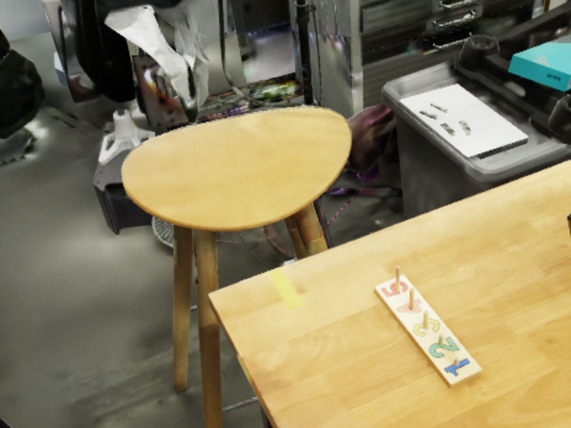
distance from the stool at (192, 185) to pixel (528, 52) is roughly 3.4 ft
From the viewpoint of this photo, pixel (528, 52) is 6.5 ft away.
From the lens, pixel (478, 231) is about 4.3 ft away.
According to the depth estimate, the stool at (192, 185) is 4.6 ft from the camera.
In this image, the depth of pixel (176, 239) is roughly 5.3 ft.
